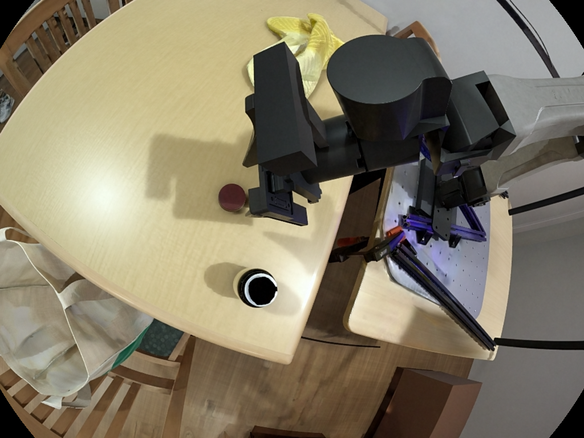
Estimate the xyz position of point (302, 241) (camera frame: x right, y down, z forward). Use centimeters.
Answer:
(1.6, 3.5, 36.0)

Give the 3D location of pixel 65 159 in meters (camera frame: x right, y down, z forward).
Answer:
(-0.377, -0.098, 0.248)

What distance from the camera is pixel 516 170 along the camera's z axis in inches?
9.43

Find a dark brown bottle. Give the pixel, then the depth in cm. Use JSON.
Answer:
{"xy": [255, 284], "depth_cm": 31.8}

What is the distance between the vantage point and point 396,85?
98 mm

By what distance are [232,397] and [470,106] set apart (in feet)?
4.303

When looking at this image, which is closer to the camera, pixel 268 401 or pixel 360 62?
pixel 360 62

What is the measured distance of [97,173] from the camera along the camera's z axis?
26.8 cm

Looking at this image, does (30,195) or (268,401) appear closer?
(30,195)

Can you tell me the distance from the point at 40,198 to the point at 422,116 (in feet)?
1.677

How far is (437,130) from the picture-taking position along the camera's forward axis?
13.9cm

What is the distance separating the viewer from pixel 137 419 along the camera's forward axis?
68.3 centimetres

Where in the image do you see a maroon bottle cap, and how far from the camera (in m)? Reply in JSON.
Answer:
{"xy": [229, 199], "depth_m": 0.323}

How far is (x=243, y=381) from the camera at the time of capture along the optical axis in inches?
36.67

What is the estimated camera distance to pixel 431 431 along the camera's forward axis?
69.7 cm

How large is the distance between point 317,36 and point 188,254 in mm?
477

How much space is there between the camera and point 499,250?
0.604 m

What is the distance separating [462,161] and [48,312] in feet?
2.557

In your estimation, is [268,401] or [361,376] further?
[361,376]
